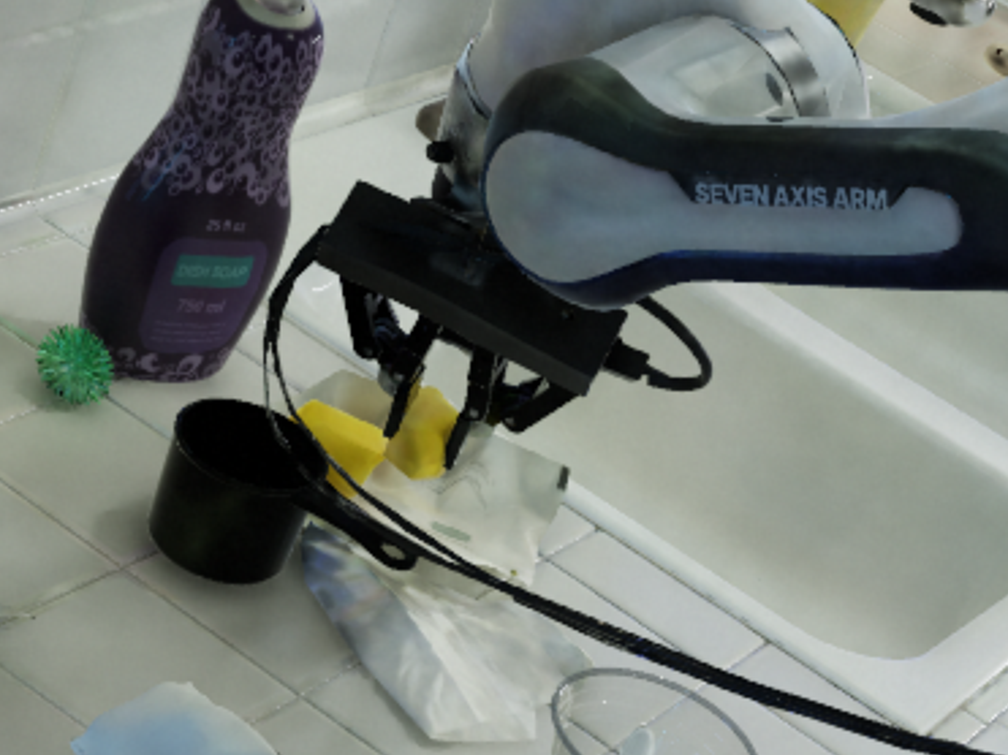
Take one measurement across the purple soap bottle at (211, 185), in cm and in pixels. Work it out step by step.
True span ≈ 8.9 cm
Edges: (135, 153), (290, 219)
Span in pixels = √((290 − 135)² + (219 − 153)²) = 168 px
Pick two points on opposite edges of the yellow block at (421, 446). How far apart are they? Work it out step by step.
True span ≈ 4.3 cm
Edges: (405, 474), (449, 402)
Span in pixels = √((449 − 405)² + (474 − 402)²) = 84 px
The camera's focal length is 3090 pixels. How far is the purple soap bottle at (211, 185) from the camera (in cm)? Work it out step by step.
Depth = focal length × true span / span in pixels = 3090 × 8.9 / 168 = 163.7 cm
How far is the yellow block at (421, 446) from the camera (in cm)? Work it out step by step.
Depth = focal length × true span / span in pixels = 3090 × 4.3 / 84 = 158.2 cm
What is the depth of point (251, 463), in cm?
151.6
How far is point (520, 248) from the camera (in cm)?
123.5
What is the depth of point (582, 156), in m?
1.200
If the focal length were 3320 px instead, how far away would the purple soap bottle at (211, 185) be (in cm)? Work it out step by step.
Depth = focal length × true span / span in pixels = 3320 × 8.9 / 168 = 175.9 cm
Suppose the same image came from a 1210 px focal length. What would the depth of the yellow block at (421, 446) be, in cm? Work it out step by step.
Depth = focal length × true span / span in pixels = 1210 × 4.3 / 84 = 61.9 cm
